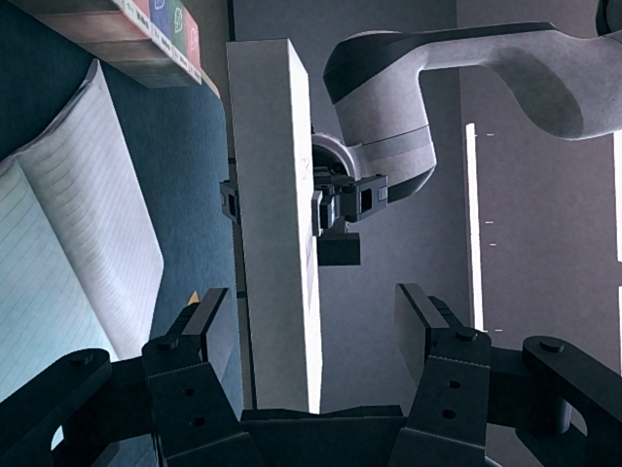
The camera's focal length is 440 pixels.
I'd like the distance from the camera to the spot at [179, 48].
40.8 centimetres from the camera.

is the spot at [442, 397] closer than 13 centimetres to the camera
yes

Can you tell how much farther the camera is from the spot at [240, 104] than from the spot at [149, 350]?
About 5.5 centimetres further away.

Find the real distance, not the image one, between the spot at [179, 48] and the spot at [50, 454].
roughly 39.5 centimetres

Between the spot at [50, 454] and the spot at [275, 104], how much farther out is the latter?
Roughly 7.6 centimetres farther from the camera.

